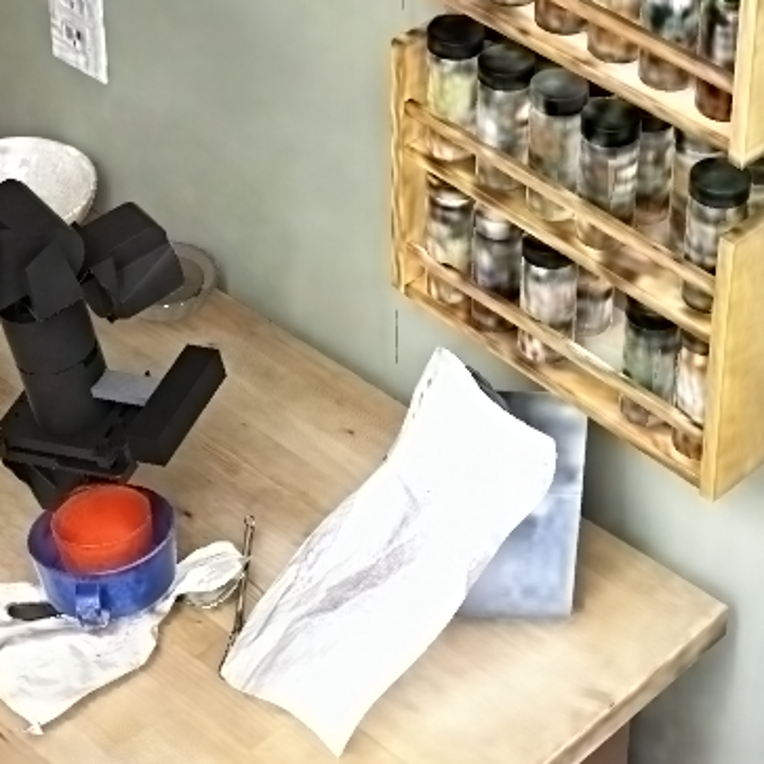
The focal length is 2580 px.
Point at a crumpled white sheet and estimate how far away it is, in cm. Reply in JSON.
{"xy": [47, 651], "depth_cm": 186.3}
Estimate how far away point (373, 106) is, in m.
2.010
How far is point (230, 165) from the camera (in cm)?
216.8
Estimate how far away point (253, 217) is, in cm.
217.8
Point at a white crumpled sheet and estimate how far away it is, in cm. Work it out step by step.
Pixel: (339, 634)
Endpoints: (288, 709), (504, 401)
Apparent size = √((504 − 288)² + (709 − 401)²) = 376 px
Real size ≈ 26.1 cm
Depth = focal length × real size / apparent size = 2580 × 26.1 / 376 = 179.1 cm
